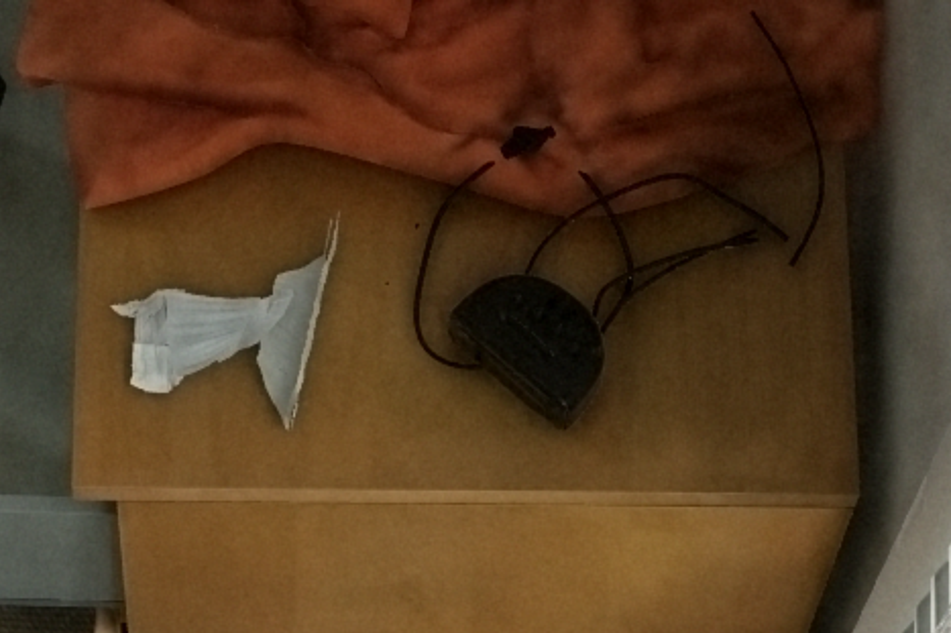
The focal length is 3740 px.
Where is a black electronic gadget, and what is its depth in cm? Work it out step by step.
Location: (546, 351)
Opposite edges: (476, 288), (596, 392)
Span in pixels = sqrt((596 - 476)**2 + (392 - 288)**2) = 159 px
Physical span ~ 9.8 cm
Depth = focal length * physical span / span in pixels = 3740 * 9.8 / 159 = 230.5 cm
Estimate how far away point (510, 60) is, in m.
2.327
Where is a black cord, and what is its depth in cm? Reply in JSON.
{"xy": [616, 222], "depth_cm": 231.6}
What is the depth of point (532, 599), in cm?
245.3
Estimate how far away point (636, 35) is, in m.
2.347
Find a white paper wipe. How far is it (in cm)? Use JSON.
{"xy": [294, 304], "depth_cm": 231.7}
